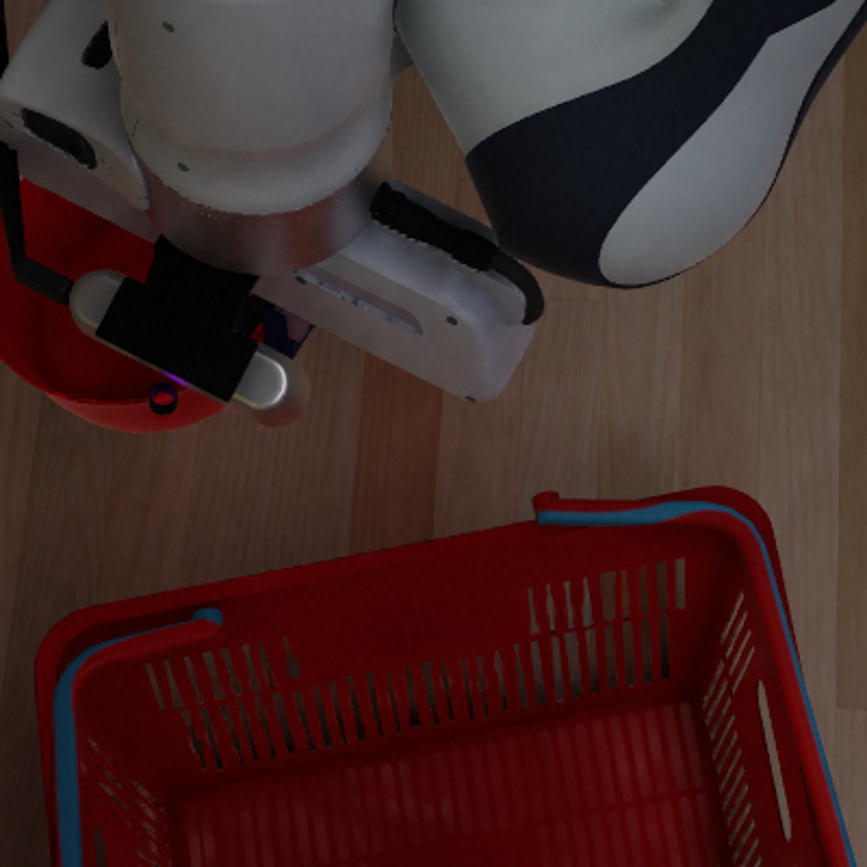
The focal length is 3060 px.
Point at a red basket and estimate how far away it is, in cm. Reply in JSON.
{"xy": [410, 803], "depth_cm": 128.5}
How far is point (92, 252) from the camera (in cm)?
121.9
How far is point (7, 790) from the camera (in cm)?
128.7
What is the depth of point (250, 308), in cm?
113.6
